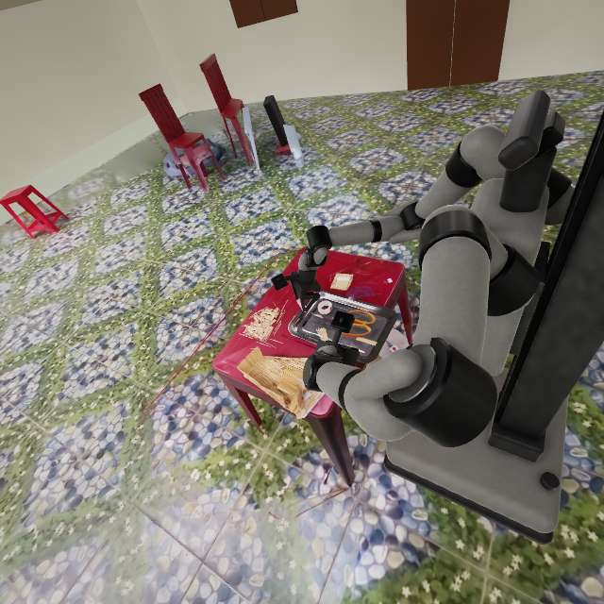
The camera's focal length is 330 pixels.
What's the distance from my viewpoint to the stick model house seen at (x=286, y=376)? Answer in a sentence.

From the viewpoint of this photo, the stick model house seen at (x=286, y=376) is 38.4 inches away.

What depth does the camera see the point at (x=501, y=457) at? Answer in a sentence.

The camera sees the point at (x=501, y=457) at a depth of 39.0 inches.

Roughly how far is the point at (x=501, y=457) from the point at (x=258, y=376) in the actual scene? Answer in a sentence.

A string stretched from the point at (x=501, y=457) to the point at (x=258, y=376) would measure 30.3 inches.

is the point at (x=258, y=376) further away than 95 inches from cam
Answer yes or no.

No.

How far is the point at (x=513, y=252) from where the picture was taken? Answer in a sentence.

From the viewpoint of this photo, the point at (x=513, y=252) is 18.2 inches away.

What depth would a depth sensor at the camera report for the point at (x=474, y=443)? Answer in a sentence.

The photo places the point at (x=474, y=443) at a depth of 40.8 inches.

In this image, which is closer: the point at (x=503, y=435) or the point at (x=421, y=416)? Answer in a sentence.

Measured from the camera, the closer of the point at (x=503, y=435) and the point at (x=421, y=416) is the point at (x=421, y=416).

